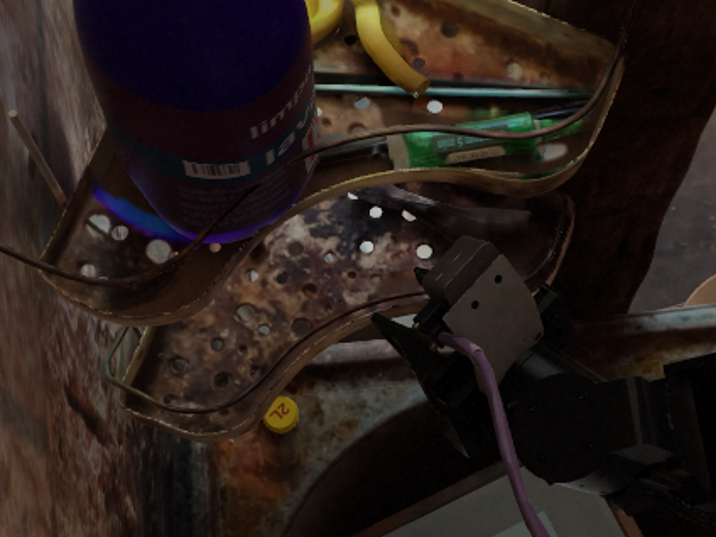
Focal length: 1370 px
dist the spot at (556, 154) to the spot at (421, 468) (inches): 21.2
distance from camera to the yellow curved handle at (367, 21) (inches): 31.3
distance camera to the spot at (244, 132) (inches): 25.2
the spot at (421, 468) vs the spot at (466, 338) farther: spot at (421, 468)
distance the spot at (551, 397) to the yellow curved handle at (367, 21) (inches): 9.7
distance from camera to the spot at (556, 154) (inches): 30.4
